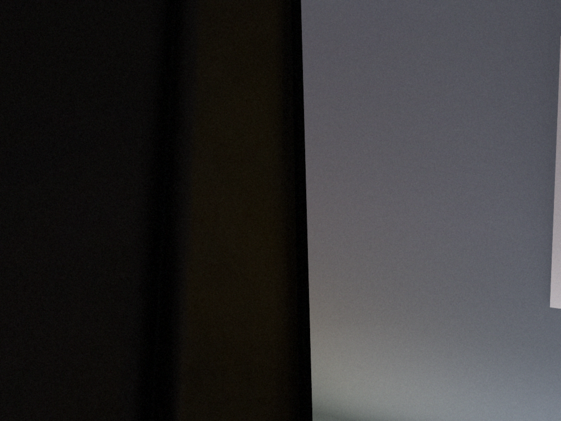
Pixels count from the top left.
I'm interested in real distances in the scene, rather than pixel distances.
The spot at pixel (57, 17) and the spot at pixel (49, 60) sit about 1.3 cm from each other.
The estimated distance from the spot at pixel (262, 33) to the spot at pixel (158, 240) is 6.0 cm.
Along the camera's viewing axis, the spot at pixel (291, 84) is 8.9 cm out.
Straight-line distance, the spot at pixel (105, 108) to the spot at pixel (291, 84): 7.7 cm.
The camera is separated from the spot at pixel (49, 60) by 15.7 cm.
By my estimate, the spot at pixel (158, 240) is 13.7 cm from the camera.
